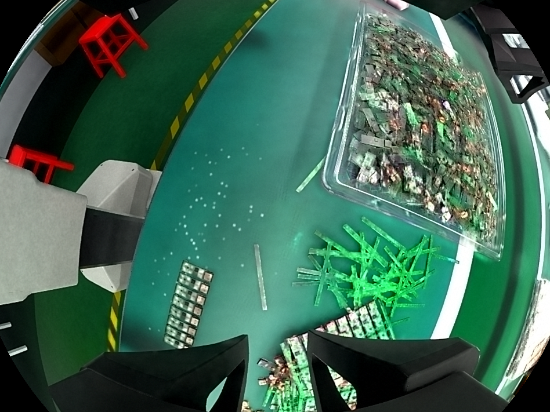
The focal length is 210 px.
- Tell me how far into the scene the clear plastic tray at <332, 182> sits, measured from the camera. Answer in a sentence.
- It's 16.6 cm away.
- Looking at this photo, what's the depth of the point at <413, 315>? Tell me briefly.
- Looks like 17.7 cm.
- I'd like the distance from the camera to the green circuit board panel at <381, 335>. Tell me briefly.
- Depth: 16.0 cm.
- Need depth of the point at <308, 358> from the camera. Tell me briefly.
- Roughly 7.8 cm from the viewpoint.
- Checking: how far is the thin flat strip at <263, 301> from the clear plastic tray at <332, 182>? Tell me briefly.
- Somewhere around 12.1 cm.
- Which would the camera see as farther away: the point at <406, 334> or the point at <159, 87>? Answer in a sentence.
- The point at <159, 87> is more distant.
